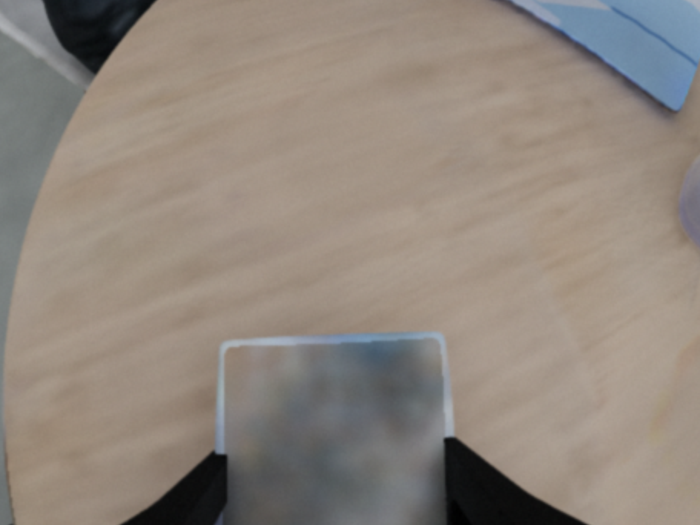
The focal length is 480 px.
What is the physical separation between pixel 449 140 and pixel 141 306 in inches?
5.87

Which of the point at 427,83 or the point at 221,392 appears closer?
the point at 221,392

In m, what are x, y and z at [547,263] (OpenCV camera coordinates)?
(0.081, 0.000, 0.188)

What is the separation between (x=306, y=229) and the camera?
0.621 feet

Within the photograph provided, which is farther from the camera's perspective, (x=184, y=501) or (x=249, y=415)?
(x=249, y=415)

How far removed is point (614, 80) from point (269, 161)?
20.2 centimetres

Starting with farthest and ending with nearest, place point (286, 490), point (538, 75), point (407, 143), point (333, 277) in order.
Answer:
point (538, 75), point (407, 143), point (333, 277), point (286, 490)

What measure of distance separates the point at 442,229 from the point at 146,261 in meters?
0.12

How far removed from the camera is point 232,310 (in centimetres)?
17.4

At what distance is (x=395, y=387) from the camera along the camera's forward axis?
104 millimetres

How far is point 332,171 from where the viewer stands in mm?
201

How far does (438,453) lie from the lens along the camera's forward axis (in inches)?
3.97

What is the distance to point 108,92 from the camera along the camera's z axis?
219 mm

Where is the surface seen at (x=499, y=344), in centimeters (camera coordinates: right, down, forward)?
(5.6, 3.0, 17.3)

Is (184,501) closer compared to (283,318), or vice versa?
(184,501)

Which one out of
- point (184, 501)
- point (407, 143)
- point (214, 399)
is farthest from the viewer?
point (407, 143)

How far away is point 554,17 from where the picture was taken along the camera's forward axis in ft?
0.82

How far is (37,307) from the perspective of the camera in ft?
0.56

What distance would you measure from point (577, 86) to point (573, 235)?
97mm

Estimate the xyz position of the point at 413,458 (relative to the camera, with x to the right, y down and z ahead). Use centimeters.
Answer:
(1.5, 4.3, 10.0)

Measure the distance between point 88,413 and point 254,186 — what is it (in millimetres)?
113

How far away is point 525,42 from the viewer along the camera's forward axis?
24.5 cm

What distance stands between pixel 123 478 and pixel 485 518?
13.2 centimetres
